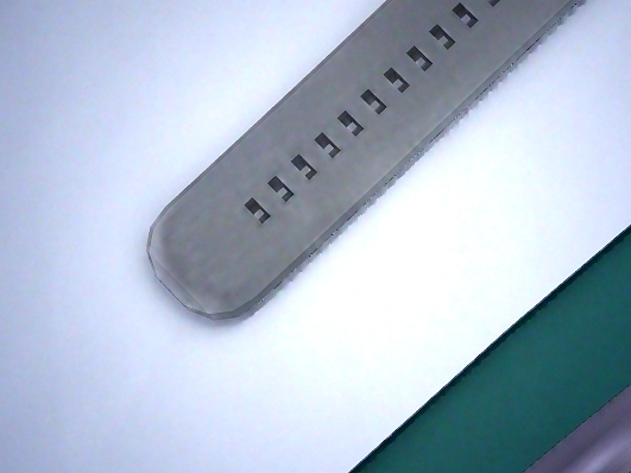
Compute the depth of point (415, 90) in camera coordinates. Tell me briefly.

58.3 centimetres from the camera.

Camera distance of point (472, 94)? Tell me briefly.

Approximately 58.3 centimetres.

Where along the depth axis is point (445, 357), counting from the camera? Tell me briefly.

The camera is 57.8 centimetres from point (445, 357).

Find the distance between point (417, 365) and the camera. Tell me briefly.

57.8 centimetres or so.

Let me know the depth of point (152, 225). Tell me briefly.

Approximately 57.9 centimetres.

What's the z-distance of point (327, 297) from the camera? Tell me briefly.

Looks like 58.0 centimetres.

